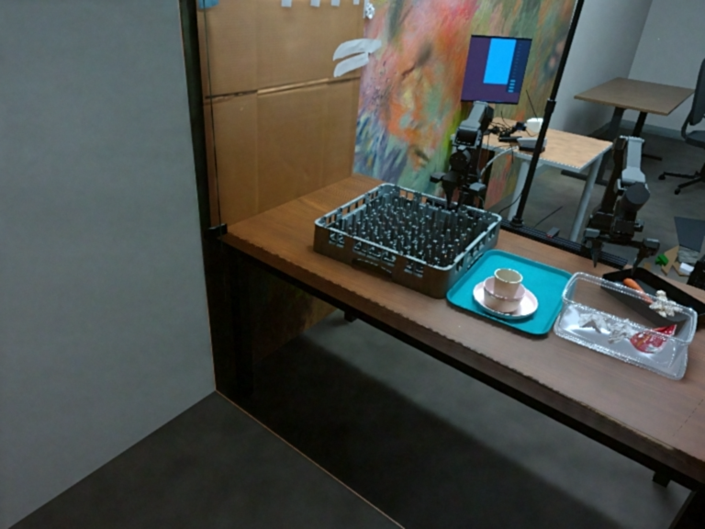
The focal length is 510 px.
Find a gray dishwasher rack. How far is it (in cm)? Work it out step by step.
Location: (428, 234)
Endpoints: (324, 215), (476, 259)
Span in pixels = √((476 - 324)² + (259 - 215)²) = 158 px
Physical span ≈ 52.8 cm
Depth = focal length × physical span / span in pixels = 510 × 52.8 / 158 = 170.4 cm
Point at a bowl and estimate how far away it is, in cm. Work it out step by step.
Location: (500, 307)
Endpoints: (483, 296), (518, 306)
Span in pixels = √((518 - 483)² + (306 - 296)²) = 36 px
Physical span ≈ 10.0 cm
Depth = focal length × physical span / span in pixels = 510 × 10.0 / 36 = 141.7 cm
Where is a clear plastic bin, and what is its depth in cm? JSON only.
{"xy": [609, 300], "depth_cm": 148.4}
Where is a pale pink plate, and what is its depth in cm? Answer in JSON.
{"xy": [523, 312], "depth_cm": 149.2}
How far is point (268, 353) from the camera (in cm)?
239.8
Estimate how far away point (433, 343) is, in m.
1.357
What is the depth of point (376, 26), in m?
2.174
